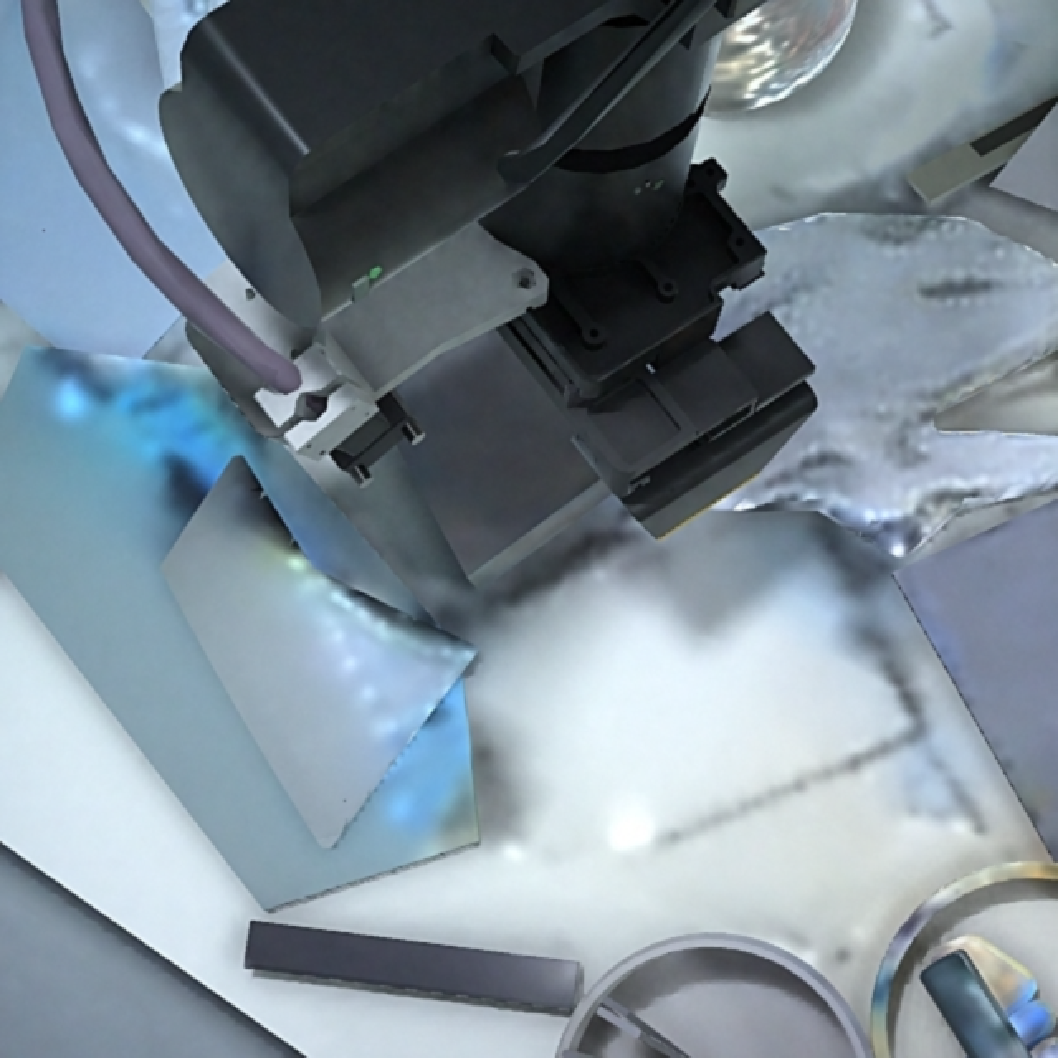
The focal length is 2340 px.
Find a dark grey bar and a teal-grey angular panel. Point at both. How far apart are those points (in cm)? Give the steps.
Dark grey bar: pixel (399, 967), depth ≈ 67.9 cm
Teal-grey angular panel: pixel (93, 572), depth ≈ 71.9 cm
Difference in the image plane ≈ 14.9 cm
Depth difference = 71.9 - 67.9 = 4.0 cm
Total distance = √(difference in the image plane² + depth difference²) = √(14.9² + 4.0²) = 15.4 cm
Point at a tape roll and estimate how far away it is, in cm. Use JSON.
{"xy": [898, 939], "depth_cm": 65.2}
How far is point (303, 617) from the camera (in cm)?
70.5
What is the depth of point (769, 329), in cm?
60.0
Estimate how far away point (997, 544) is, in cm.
68.4
